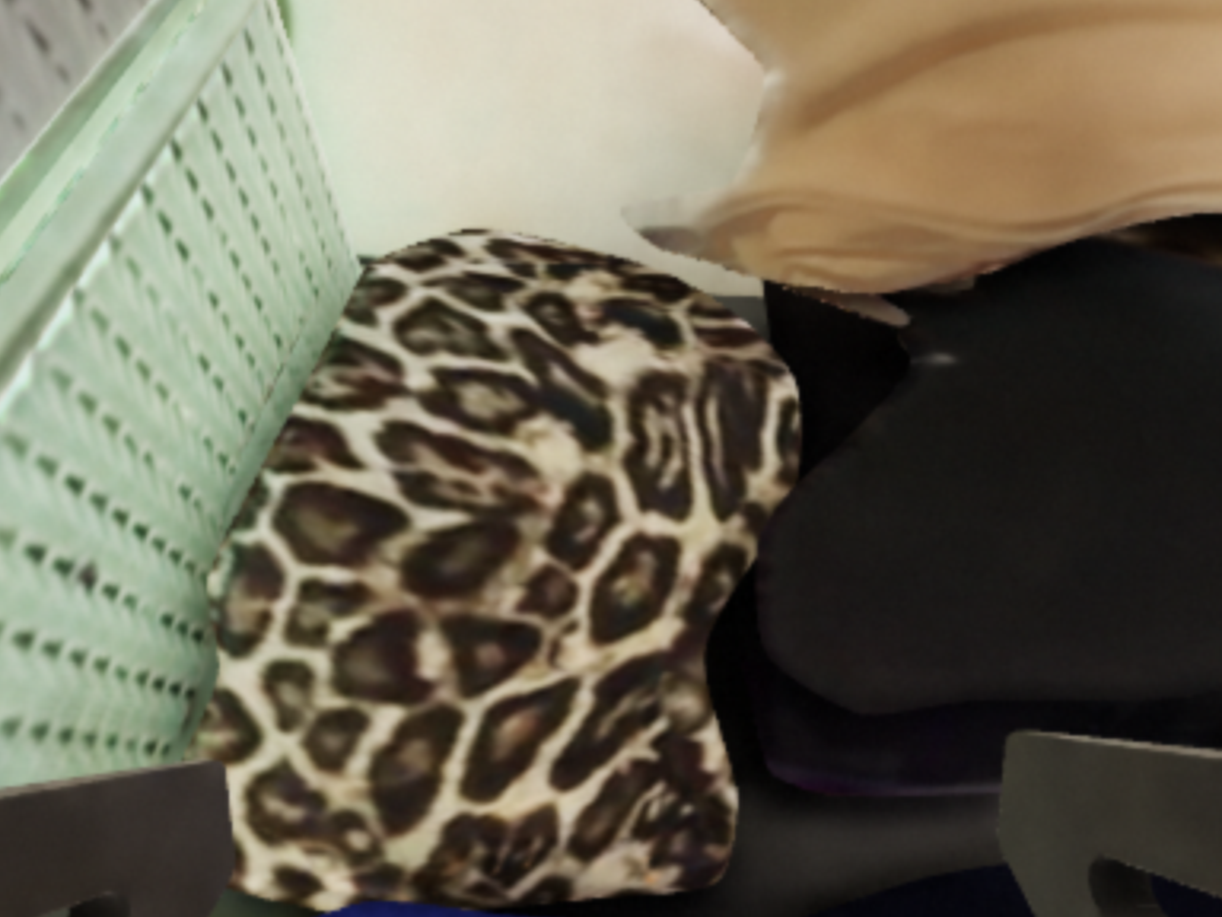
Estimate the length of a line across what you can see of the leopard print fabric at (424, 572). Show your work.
Actual size ≈ 13.9 cm
Opposite edges: (226, 537), (714, 624)
Size in pixels = √((714 - 226)² + (624 - 537)²) = 496 px
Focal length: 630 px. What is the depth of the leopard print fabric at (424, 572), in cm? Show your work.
Distance = focal length × actual size / size in pixels = 630 × 13.9 / 496 = 17.7 cm
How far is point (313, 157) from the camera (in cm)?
22.8
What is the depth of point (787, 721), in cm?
17.6
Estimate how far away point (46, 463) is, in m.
0.133
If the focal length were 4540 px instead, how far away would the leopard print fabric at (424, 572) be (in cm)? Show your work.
Distance = focal length × actual size / size in pixels = 4540 × 13.9 / 496 = 127.2 cm
